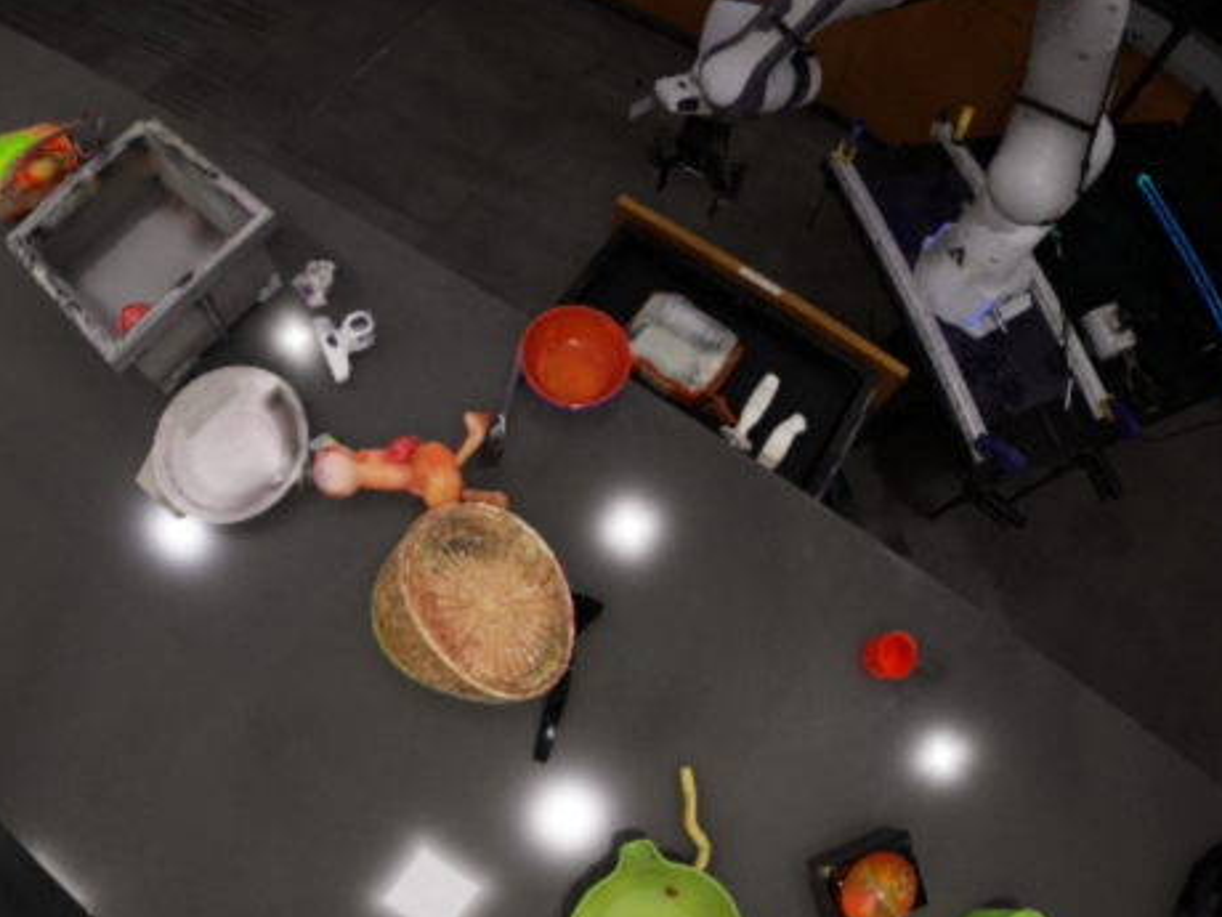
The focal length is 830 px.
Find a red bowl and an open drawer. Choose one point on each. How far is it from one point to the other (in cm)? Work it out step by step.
Red bowl: at (585, 349), depth ≈ 107.4 cm
Open drawer: at (859, 373), depth ≈ 115.5 cm
Gap in the image plane ≈ 41.5 cm
Depth gap = 115.5 - 107.4 = 8.1 cm
Distance = √(gap in the image plane² + depth gap²) = √(41.5² + 8.1²) = 42.3 cm
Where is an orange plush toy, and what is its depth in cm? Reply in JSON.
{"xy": [429, 479], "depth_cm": 93.4}
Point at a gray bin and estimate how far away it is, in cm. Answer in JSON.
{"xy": [99, 256], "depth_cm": 113.0}
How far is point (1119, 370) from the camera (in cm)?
117.2
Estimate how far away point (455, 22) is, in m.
2.529
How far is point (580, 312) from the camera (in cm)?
105.0
